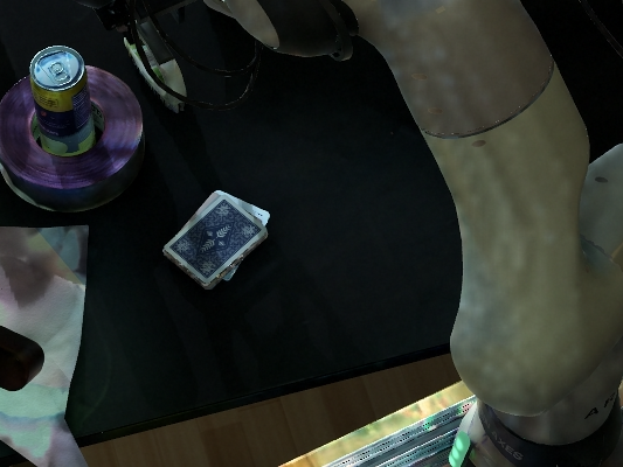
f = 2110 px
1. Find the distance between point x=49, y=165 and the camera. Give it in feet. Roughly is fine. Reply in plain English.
The distance between the lens and point x=49, y=165 is 7 feet.
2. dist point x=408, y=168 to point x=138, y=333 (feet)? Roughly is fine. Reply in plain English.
Taking depth into account, point x=408, y=168 and point x=138, y=333 are 1 foot apart.
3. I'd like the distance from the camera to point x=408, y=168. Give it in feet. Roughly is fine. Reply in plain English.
In camera coordinates, point x=408, y=168 has a depth of 7 feet.
